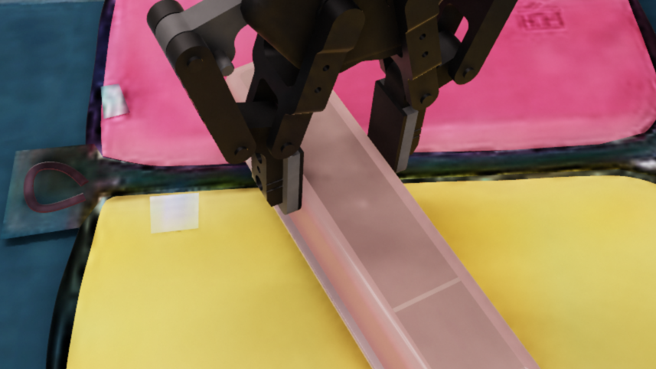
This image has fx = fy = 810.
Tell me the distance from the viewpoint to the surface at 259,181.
Roughly 12.6 inches

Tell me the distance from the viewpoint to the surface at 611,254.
Roughly 14.1 inches

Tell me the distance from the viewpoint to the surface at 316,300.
Roughly 13.5 inches

